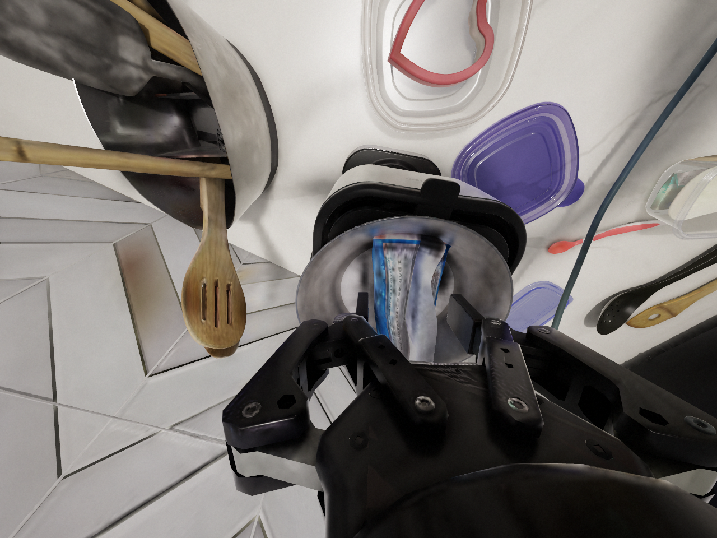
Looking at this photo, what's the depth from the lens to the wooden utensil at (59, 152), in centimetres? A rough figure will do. 19 cm
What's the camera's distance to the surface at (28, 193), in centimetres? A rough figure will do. 32 cm
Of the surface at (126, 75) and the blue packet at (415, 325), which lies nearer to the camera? the blue packet at (415, 325)
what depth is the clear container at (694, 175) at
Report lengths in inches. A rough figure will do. 12 in
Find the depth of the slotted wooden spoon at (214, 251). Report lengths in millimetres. 241 mm
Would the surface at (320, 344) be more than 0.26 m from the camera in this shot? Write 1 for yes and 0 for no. 0
